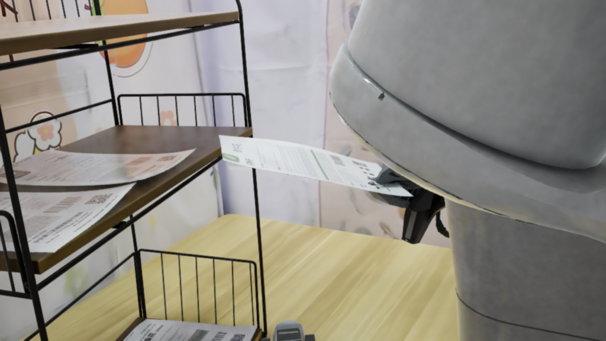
The estimated depth of the white seed packet at (x=25, y=172) from the camera is 21.8 inches.
The range from the camera to pixel (x=462, y=151) is 7.5 inches.
Measured in 3D, the distance from the rack at (x=74, y=28) to the white seed packet at (x=25, y=172) is 7.6 inches.
The rack at (x=74, y=28) has a depth from the camera of 16.7 inches.
Relative to the camera, pixel (x=585, y=31) sits at a depth of 6.9 inches.
Along the camera's viewing axis, pixel (x=565, y=25) is 6.8 inches out.
